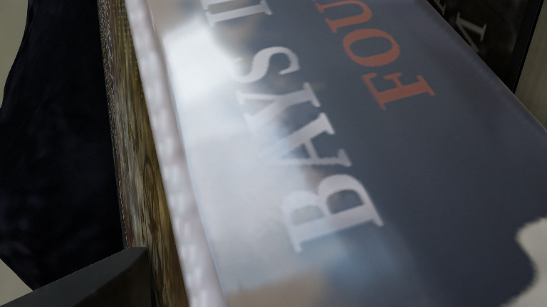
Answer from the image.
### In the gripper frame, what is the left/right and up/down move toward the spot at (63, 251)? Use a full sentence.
The gripper should go 4.7 inches to the left and 2.8 inches down.

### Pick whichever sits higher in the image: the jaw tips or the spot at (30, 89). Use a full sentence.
In the image, the spot at (30, 89) appears higher than the jaw tips.

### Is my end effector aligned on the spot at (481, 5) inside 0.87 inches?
Nope.

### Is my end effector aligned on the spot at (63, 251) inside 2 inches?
Nope.

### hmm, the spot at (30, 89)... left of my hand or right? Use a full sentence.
To line up with the spot at (30, 89), the gripper must shift left.

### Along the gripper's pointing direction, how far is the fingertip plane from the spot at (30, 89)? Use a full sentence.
Looking down the gripper's axis, the fingertips are behind the spot at (30, 89) by 9.2 inches.

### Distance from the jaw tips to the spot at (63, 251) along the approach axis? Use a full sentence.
Projected onto the approach axis, the distance from the fingertips to the spot at (63, 251) comes to 5.8 inches.

